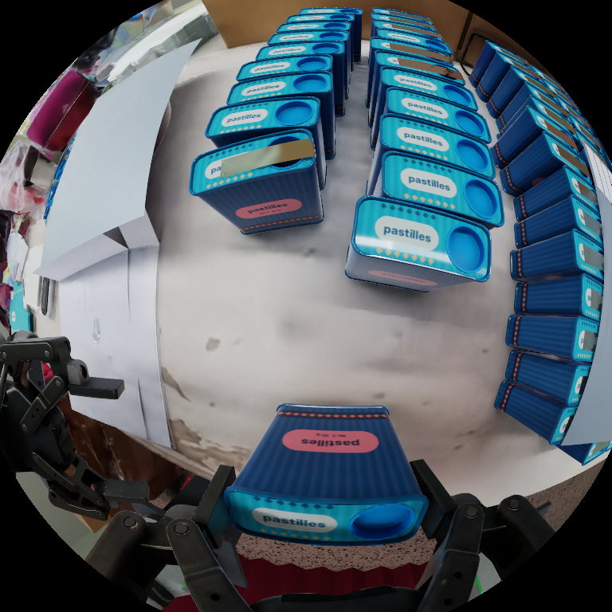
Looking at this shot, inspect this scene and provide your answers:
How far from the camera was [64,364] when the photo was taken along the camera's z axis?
8.5cm

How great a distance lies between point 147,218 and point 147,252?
44 mm

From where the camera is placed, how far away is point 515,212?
0.18 meters

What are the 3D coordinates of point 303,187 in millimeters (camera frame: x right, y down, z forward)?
(-2, -77, 137)

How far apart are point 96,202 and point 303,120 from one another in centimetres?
23.0

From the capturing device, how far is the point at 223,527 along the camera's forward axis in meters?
0.06

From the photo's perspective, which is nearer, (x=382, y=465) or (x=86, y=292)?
(x=382, y=465)

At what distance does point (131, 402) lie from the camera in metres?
0.23

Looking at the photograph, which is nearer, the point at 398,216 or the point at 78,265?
the point at 398,216

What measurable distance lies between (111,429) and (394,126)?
1064 millimetres

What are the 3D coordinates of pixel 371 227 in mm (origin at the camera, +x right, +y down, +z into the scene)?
(33, -40, 110)

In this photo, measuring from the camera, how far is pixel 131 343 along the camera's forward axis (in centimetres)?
23.2

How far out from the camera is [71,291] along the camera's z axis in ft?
0.84

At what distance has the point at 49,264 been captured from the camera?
202 mm

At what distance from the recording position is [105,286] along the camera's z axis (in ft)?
0.79

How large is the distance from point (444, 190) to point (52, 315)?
24.52 inches

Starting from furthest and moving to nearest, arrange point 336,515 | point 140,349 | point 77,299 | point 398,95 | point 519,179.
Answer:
point 77,299 → point 140,349 → point 519,179 → point 398,95 → point 336,515
